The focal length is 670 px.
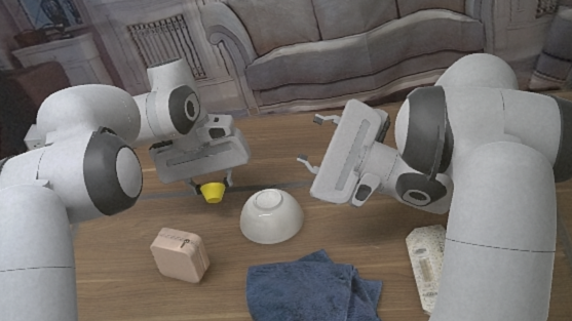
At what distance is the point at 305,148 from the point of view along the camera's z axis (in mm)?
1633

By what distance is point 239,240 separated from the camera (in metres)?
1.428

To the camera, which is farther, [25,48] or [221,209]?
[25,48]

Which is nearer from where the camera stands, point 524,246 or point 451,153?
point 524,246

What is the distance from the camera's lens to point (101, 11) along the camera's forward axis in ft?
5.100

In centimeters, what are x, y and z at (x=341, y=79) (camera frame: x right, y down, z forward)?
(13.5, -19.8, 165.7)

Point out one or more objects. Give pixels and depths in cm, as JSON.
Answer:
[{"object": "pink box", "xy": [172, 261], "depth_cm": 132.3}, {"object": "white bowl", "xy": [266, 224], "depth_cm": 139.2}, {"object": "blue towel", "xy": [277, 298], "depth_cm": 120.4}]

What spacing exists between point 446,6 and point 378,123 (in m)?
0.452

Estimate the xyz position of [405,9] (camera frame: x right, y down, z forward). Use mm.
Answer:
(272, -345, 1561)

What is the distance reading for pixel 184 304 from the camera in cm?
131.6

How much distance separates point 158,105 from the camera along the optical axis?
1229 millimetres

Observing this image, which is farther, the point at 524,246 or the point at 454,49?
the point at 454,49

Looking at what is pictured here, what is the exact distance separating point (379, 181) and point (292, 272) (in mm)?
243

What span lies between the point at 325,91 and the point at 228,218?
0.425 meters

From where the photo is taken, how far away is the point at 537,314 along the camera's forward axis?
0.671m

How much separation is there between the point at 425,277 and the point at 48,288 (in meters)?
0.747

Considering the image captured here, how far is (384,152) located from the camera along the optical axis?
49.02 inches

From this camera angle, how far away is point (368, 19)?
1.541 metres
